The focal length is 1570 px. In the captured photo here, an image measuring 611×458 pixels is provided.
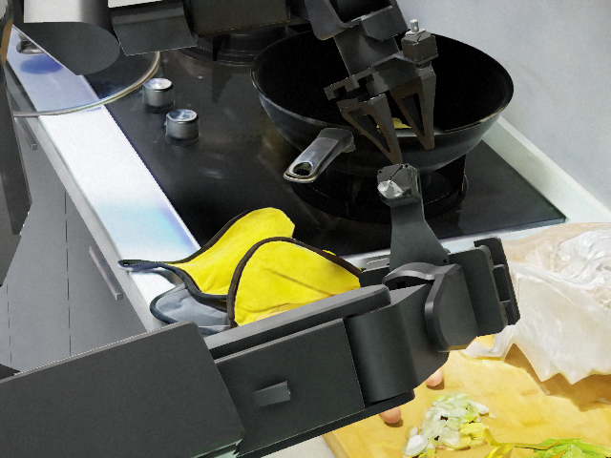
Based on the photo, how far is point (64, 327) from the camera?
223.5 cm

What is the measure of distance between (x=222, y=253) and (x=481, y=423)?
15.35 inches

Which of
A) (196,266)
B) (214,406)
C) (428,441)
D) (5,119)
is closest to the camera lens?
(214,406)

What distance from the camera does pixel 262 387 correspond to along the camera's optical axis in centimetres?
97.6

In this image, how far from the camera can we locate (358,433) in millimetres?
1476

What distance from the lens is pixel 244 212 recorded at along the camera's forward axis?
179.8 cm

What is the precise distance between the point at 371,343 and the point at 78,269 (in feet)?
3.70

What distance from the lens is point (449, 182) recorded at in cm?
195.2

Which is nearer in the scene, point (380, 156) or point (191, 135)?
point (380, 156)

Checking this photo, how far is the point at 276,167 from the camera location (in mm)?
1973

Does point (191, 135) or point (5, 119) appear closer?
point (5, 119)

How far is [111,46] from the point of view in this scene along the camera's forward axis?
1.66 m

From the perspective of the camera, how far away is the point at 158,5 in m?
1.62

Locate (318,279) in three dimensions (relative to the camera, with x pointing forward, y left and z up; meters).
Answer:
(1.676, -0.014, -0.053)

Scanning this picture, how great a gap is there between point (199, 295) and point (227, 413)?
0.76m

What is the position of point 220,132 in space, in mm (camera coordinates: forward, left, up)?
(2051, 112, 126)

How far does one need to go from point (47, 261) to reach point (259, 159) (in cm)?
44.8
